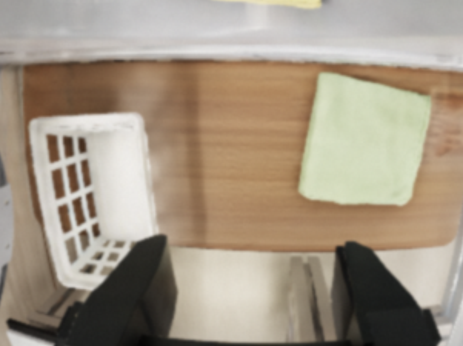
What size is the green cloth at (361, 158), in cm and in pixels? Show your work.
Actual size ≈ 10.6 cm
Opposite edges: (353, 204), (376, 83)
Size in the image = sqrt((376 - 353)^2 + (204 - 83)^2) = 123 px
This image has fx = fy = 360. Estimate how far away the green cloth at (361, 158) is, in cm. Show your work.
Depth = focal length * actual size / size in the image = 360 * 10.6 / 123 = 31.0 cm
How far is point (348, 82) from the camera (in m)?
0.29
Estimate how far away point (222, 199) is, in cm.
31.1
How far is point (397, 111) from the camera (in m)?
0.29
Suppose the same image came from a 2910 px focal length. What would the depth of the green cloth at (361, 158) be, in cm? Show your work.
Depth = focal length * actual size / size in the image = 2910 * 10.6 / 123 = 250.8 cm
